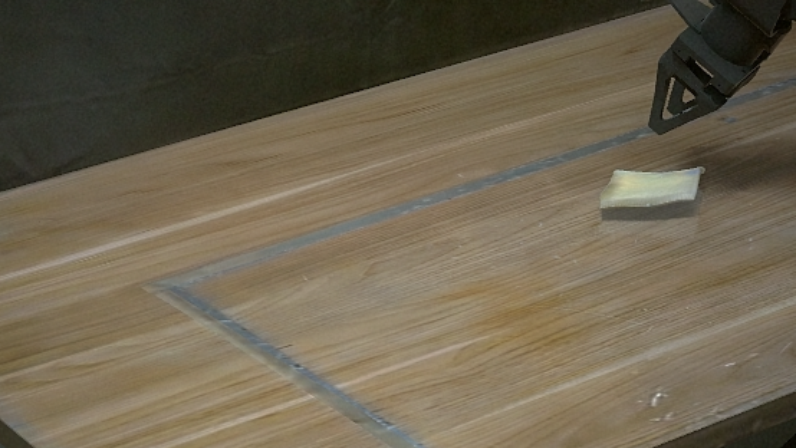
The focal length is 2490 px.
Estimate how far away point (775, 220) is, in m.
2.164
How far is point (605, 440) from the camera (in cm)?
181.9
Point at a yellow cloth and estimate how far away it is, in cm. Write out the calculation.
Pixel: (677, 190)
Edge pixels: (602, 191), (698, 186)
Apparent size = √((698 − 602)² + (191 − 186)²) = 96 px
Real size ≈ 8.5 cm
Distance from the camera = focal length × real size ÷ apparent size = 2490 × 8.5 ÷ 96 = 220.5 cm
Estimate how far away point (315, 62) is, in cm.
243.9
